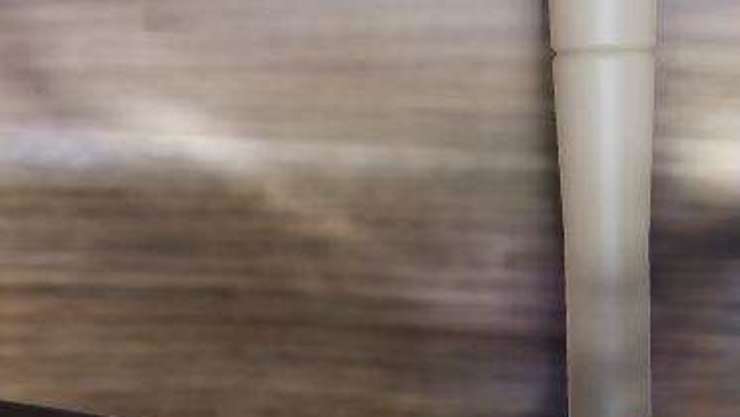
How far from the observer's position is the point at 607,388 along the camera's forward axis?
0.243 meters

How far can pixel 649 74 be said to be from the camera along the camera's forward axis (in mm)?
240

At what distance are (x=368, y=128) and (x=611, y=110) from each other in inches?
2.02

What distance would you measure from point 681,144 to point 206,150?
92mm

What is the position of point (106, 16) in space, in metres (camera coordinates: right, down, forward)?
(-0.049, -0.036, 0.264)

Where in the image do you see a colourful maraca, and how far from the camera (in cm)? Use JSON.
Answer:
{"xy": [603, 4], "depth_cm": 23.5}

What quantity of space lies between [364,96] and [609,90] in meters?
0.051

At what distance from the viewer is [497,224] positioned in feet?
0.881

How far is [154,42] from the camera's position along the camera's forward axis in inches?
10.41

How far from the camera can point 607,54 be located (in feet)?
0.776

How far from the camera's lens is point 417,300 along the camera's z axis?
0.895 ft

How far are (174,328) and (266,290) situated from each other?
0.066ft

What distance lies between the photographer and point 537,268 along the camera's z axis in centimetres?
27.0

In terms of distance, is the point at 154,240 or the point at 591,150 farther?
the point at 154,240

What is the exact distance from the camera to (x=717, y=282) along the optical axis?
0.269 meters

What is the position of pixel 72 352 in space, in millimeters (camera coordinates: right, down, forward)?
(-59, 29, 279)
